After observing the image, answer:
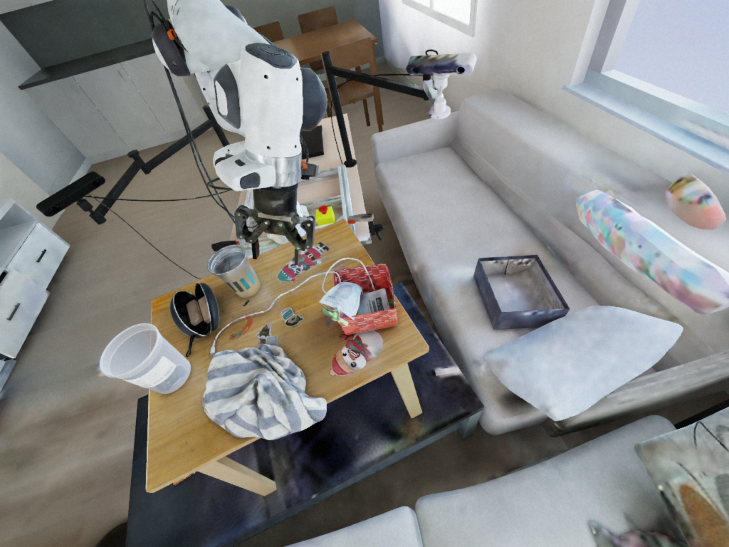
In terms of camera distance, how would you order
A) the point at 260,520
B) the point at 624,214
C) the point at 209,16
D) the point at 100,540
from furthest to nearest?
the point at 100,540, the point at 624,214, the point at 260,520, the point at 209,16

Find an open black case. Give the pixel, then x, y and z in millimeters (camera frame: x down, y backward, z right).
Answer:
[184, 297], at (64, -858, -487)

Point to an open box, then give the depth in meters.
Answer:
(530, 283), 1.429 meters

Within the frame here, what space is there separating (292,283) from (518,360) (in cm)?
80.1

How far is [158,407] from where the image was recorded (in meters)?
0.694

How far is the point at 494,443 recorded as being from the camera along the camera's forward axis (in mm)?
1346

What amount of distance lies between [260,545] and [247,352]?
1.095 meters

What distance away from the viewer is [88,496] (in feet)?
4.860

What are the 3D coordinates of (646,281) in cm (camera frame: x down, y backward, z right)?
(3.2, -123.3, 109.3)

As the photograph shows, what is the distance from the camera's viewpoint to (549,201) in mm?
1601

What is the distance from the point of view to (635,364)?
0.947 meters

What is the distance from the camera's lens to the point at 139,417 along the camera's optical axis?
1255mm

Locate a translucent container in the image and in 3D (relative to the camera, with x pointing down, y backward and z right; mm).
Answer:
[132, 351], at (169, -689, -504)

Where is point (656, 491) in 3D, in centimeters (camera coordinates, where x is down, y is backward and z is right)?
(59.5, -86.9, 80.0)

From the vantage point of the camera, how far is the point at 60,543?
4.529 feet

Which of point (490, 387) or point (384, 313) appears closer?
point (384, 313)

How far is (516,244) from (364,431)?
1.191m

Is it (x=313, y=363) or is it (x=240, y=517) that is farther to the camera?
(x=240, y=517)

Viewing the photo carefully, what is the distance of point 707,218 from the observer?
42.09 inches

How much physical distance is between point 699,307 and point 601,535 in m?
0.654

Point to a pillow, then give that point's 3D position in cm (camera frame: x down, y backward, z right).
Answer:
(599, 339), at (21.2, -102.0, 75.6)
